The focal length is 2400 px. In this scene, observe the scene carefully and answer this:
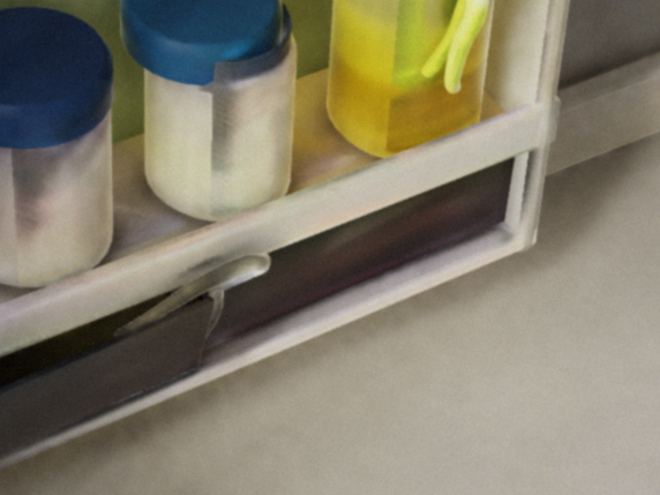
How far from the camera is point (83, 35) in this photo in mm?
1024

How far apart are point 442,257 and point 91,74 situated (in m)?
0.251

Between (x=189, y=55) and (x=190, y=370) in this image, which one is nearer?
(x=189, y=55)

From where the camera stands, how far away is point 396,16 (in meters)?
1.079

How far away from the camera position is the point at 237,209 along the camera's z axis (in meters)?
1.093

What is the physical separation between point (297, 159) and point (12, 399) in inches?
7.40

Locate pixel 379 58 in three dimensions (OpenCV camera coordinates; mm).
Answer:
(22, -87, 1098)

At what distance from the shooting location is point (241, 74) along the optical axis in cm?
104.3

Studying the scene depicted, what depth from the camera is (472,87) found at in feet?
3.684

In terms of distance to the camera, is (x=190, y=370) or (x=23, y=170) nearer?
(x=23, y=170)

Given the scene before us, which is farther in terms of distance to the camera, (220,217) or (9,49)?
(220,217)

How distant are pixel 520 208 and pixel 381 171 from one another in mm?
109

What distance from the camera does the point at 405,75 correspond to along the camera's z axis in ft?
3.610

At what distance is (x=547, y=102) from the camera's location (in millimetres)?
1147

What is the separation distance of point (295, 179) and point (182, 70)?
0.354ft

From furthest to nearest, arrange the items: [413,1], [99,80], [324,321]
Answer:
[324,321]
[413,1]
[99,80]

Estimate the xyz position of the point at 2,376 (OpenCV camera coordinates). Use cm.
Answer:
(-15.0, 5.9, 109.6)

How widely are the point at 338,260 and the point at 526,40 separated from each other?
0.451 ft

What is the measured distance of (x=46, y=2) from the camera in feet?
3.481

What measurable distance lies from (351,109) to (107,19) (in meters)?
0.125

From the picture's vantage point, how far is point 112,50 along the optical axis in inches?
43.34

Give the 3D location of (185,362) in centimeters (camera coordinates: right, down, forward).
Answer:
(-6.7, 5.4, 111.5)

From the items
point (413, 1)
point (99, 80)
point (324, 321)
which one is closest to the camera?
point (99, 80)
